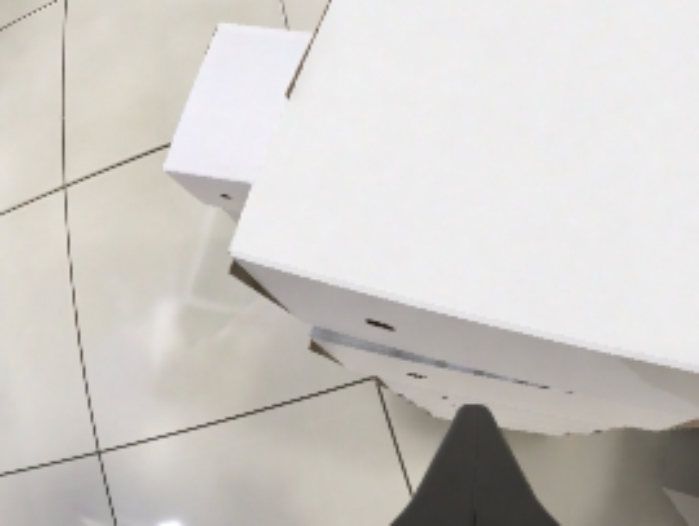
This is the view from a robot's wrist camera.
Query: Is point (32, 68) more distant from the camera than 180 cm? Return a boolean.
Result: false
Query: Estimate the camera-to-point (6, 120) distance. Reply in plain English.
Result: From the viewpoint of this photo, point (6, 120) is 102.4 cm away.
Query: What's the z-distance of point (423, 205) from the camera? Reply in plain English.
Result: Seen from the camera, point (423, 205) lies at a depth of 15.4 cm.
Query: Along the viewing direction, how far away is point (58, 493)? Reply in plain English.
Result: Point (58, 493) lies at roughly 82.7 cm from the camera.
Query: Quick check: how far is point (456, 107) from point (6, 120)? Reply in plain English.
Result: Point (456, 107) and point (6, 120) are 109.4 cm apart.
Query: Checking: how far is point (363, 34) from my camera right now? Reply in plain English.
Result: The range from the camera to point (363, 34) is 17.1 cm.
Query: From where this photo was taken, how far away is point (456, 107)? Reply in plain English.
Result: The z-distance from the camera to point (456, 107) is 15.9 cm.
